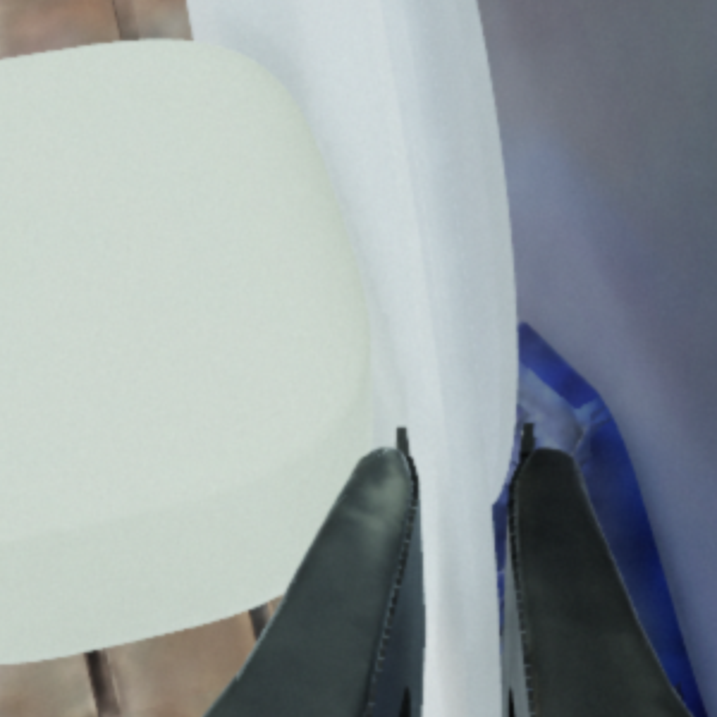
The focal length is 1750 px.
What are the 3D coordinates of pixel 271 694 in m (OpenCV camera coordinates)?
(-0.005, 0.020, 0.105)

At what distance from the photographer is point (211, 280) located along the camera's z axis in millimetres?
196

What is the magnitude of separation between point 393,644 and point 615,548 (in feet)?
0.653

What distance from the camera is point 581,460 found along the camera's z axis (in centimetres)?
31.5

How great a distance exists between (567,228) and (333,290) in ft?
0.423

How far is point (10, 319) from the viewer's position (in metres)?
0.194

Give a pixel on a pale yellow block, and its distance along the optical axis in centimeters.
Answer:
(41, 450), 18.2 centimeters

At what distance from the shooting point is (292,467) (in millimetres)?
181

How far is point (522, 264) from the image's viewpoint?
0.363 meters

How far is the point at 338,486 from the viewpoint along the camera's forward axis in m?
0.190

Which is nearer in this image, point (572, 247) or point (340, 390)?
point (340, 390)

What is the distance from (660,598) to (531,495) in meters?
0.185

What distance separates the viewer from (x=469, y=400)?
0.111 meters

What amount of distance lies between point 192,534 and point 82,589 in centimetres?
1.3

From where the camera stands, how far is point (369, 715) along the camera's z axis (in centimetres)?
10.4

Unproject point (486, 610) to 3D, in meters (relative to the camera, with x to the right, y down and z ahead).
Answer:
(0.009, 0.017, 0.118)
